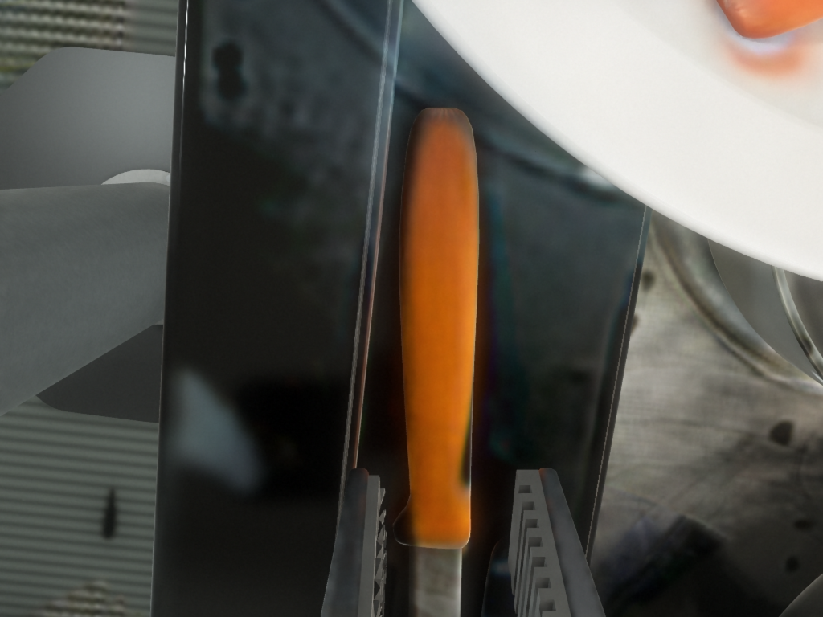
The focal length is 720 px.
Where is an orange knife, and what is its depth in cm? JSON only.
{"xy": [452, 304], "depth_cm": 15.6}
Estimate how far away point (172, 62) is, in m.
0.954
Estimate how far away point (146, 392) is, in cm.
104.1
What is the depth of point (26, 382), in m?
0.528
